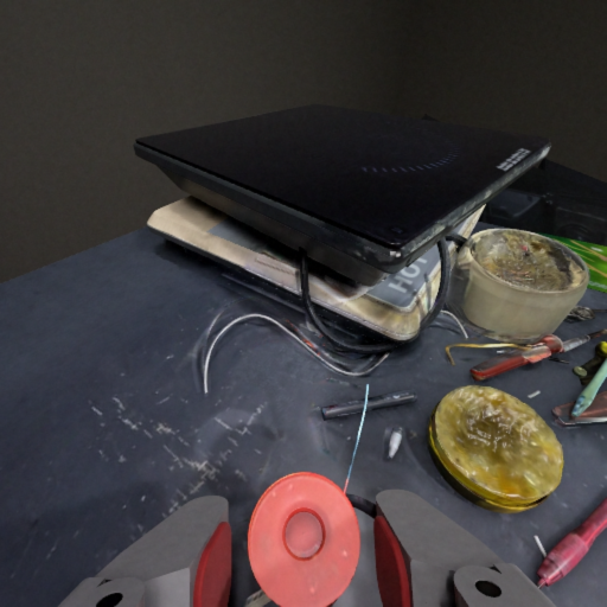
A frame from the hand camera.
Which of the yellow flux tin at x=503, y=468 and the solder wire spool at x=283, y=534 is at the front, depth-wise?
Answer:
The solder wire spool
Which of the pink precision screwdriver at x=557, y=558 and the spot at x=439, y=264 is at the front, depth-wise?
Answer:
The pink precision screwdriver at x=557, y=558
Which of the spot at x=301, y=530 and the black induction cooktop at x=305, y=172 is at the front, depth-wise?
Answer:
The spot at x=301, y=530
